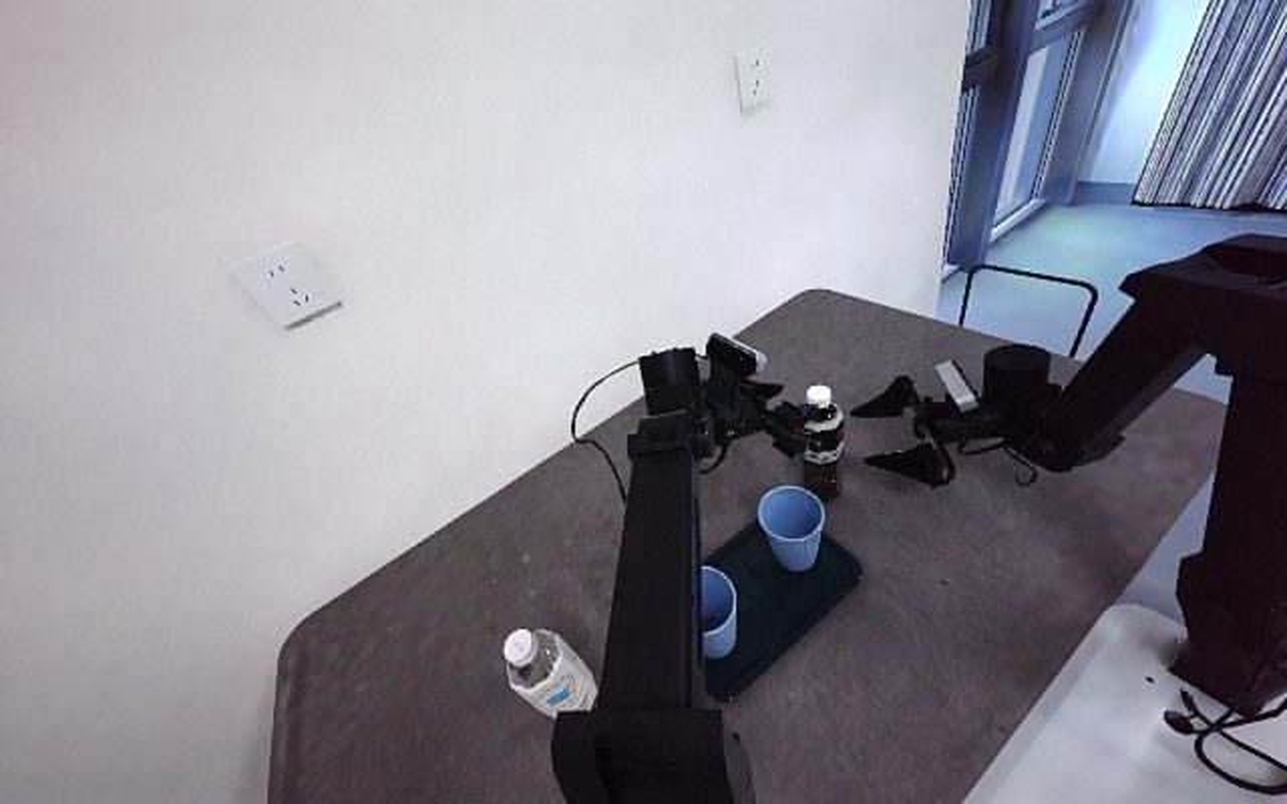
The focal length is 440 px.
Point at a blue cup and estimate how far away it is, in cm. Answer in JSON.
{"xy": [797, 517], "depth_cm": 62.8}
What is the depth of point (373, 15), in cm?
53.2
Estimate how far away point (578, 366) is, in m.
0.894
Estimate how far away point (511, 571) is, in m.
0.752
